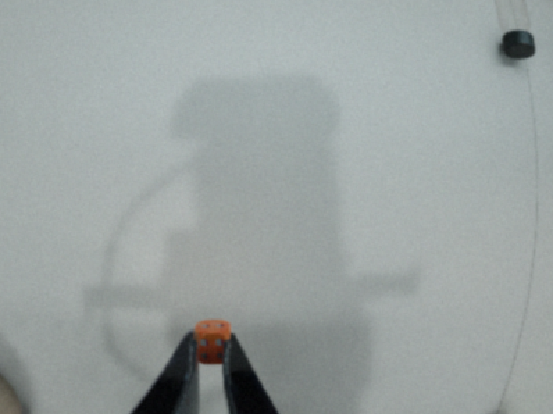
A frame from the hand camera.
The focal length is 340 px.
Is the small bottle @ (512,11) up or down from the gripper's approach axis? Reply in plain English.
To aim directly at the small bottle @ (512,11), the end effector must shift, in its own frame, up.
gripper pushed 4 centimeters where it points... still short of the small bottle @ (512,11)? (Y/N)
Y
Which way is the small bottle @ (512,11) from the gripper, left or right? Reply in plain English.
From the hand's current position, the small bottle @ (512,11) is to the right.
